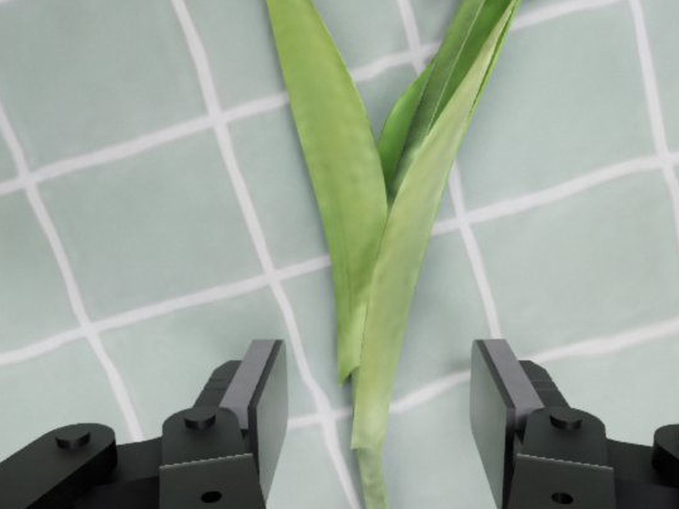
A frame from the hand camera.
Q: distance between the spot at x=551, y=426 and the tulip at x=369, y=192?

2.4in

Please report the distance between the lens and the spot at x=415, y=116.

5.7in

Let me know the depth of the tulip at x=369, y=192.

5.8in

